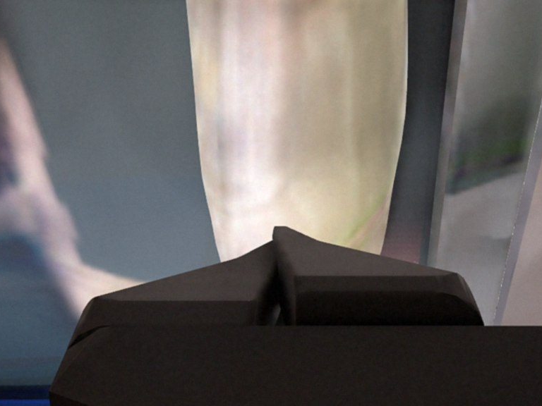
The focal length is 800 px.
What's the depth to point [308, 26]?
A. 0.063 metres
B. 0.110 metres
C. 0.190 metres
C
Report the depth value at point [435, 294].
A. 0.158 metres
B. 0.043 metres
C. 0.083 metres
C
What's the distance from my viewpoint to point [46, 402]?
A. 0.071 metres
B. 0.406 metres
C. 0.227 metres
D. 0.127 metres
B
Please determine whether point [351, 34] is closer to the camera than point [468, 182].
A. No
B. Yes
B
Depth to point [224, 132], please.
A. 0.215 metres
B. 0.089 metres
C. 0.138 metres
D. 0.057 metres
A
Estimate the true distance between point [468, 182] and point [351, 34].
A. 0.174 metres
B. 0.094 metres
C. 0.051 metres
B
